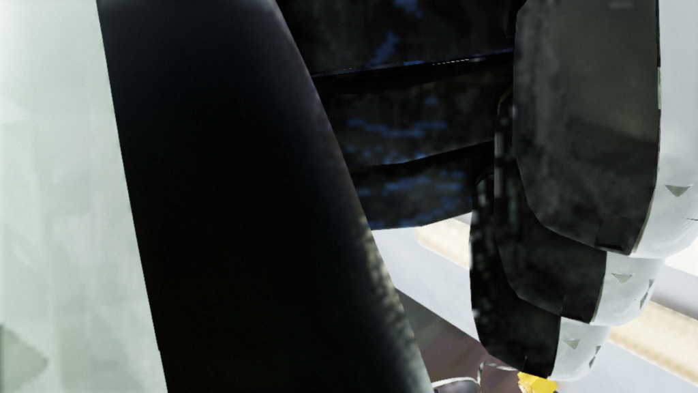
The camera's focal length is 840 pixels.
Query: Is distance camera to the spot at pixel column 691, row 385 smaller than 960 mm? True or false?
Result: True.
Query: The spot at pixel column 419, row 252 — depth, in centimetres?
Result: That's 73.5 cm.
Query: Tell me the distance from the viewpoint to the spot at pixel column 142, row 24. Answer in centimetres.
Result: Roughly 7.3 cm.
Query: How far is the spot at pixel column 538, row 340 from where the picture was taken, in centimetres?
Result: Depth: 10.6 cm.
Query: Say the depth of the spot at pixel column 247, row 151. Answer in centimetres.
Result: Close to 6.5 cm.
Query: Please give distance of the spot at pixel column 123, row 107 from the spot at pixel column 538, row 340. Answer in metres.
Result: It's about 0.063 m.
